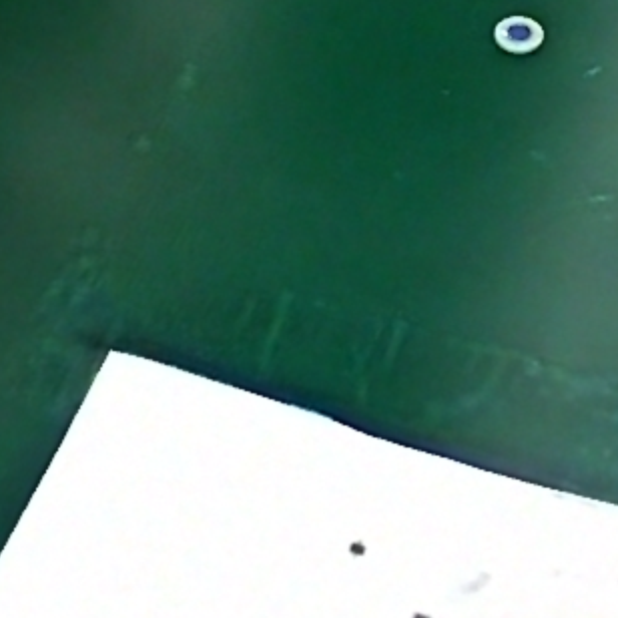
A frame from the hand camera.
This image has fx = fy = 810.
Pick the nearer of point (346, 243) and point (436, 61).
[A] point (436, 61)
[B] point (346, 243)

B

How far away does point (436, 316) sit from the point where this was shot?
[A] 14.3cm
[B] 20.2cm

B

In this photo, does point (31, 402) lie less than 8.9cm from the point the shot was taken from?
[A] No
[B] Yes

A

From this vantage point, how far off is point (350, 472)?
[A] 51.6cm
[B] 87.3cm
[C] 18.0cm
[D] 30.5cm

C

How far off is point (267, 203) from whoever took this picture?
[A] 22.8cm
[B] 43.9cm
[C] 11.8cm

A

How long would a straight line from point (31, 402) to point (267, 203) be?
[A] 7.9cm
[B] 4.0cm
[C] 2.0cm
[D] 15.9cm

A

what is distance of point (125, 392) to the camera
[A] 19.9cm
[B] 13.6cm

A

